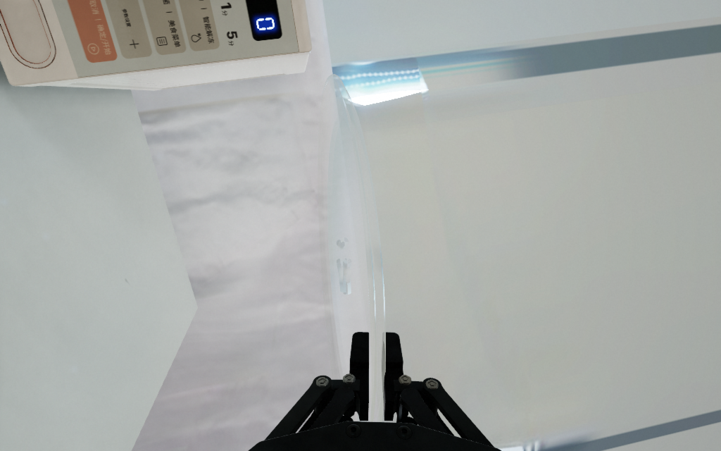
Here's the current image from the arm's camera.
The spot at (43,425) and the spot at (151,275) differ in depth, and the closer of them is the spot at (43,425).
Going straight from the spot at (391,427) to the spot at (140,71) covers 0.337 metres.
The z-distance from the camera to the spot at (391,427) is 0.128 metres.
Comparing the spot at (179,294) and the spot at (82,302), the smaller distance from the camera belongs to the spot at (82,302).
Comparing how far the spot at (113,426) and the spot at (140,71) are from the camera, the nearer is the spot at (140,71).
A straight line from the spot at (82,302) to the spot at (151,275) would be 0.156 metres long.
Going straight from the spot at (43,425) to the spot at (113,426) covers 0.099 metres.
